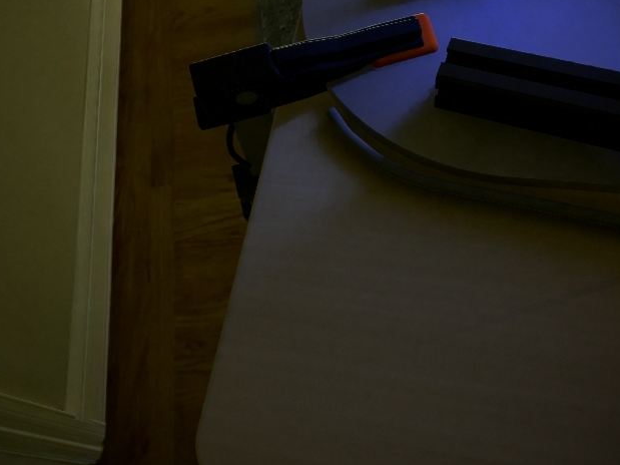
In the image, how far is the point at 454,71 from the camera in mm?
219

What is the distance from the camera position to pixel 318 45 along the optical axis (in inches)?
9.38

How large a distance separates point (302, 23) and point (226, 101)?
0.060 meters

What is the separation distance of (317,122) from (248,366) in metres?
0.102

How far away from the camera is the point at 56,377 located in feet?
3.431

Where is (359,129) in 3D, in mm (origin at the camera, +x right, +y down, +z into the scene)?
(20, -42, 246)

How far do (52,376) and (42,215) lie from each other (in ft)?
0.926

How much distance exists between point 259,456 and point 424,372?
0.201 ft

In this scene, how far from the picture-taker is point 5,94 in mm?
1033

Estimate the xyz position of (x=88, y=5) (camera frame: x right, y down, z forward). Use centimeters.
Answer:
(-52.9, -54.2, 145.3)

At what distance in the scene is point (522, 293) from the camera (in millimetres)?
209

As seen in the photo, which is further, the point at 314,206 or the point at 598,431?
the point at 314,206

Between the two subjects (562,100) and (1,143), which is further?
(1,143)

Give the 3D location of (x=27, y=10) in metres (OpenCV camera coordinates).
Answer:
(-0.536, -0.421, 1.155)

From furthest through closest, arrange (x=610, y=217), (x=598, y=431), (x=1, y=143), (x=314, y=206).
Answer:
(x=1, y=143), (x=314, y=206), (x=610, y=217), (x=598, y=431)

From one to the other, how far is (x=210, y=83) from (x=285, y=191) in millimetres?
51

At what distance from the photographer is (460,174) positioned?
229 millimetres

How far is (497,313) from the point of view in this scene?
0.680ft

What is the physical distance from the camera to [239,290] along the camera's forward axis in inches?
8.88

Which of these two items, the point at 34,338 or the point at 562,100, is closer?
the point at 562,100

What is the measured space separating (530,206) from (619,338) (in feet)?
0.172

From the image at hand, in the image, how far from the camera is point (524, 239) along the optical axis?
21.6 cm

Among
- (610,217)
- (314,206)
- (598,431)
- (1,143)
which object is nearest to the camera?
(598,431)
